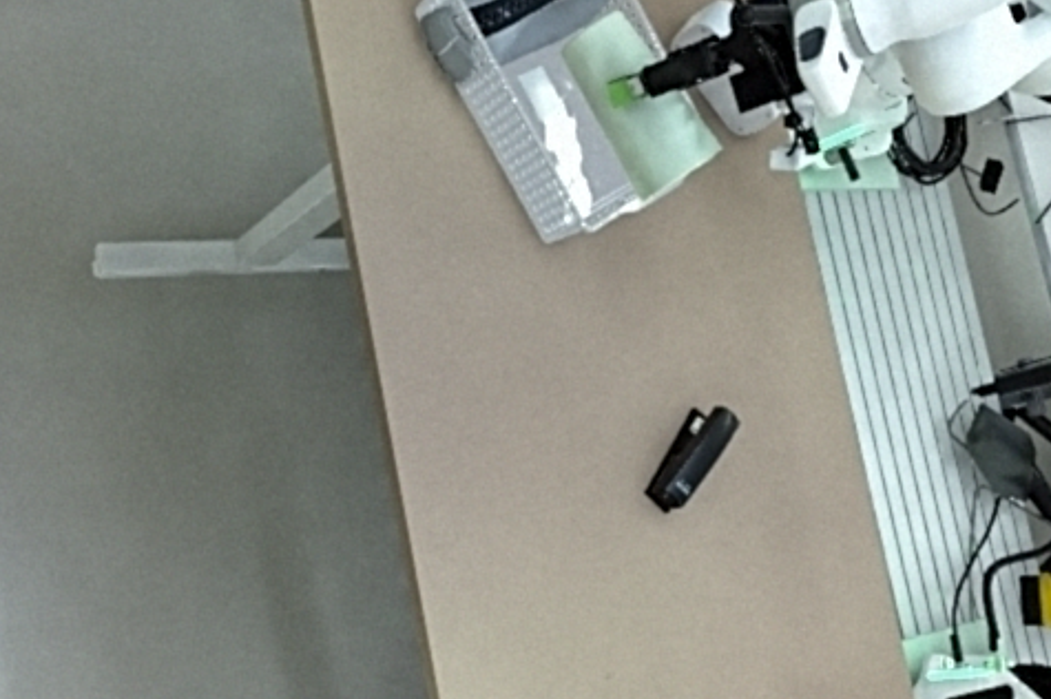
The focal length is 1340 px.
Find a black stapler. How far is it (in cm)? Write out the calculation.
Pixel: (691, 441)
Opposite edges: (660, 508), (722, 404)
Apparent span = sqrt((722 - 660)^2 + (508 - 404)^2) = 121 px
True span ≈ 12.2 cm
Distance = focal length * true span / apparent span = 1340 * 12.2 / 121 = 135.1 cm
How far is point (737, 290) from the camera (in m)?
1.47
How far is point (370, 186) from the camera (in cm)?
125.3
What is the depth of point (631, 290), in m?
1.39
